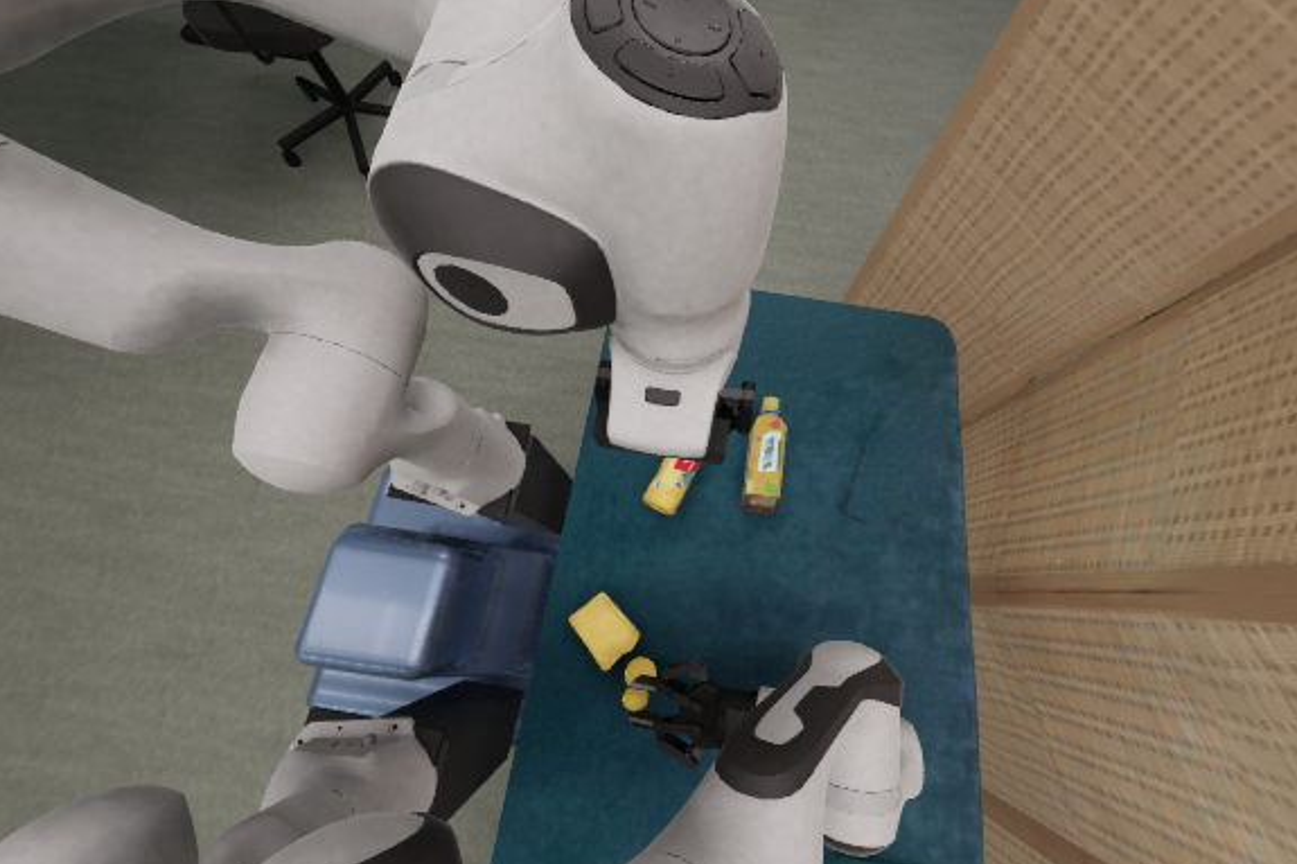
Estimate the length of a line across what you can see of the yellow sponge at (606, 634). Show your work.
True size ≈ 9.7 cm
Edge pixels: (583, 607), (624, 654)
Apparent size = √((624 - 583)² + (654 - 607)²) = 62 px
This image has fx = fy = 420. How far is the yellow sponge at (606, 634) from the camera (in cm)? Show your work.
Distance = focal length × true size / apparent size = 420 × 9.7 / 62 = 65.7 cm
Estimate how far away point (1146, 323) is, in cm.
69.7
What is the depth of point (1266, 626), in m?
0.422
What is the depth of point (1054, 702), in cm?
70.9
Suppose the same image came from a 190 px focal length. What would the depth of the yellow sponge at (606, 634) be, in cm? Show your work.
Distance = focal length × true size / apparent size = 190 × 9.7 / 62 = 29.7 cm
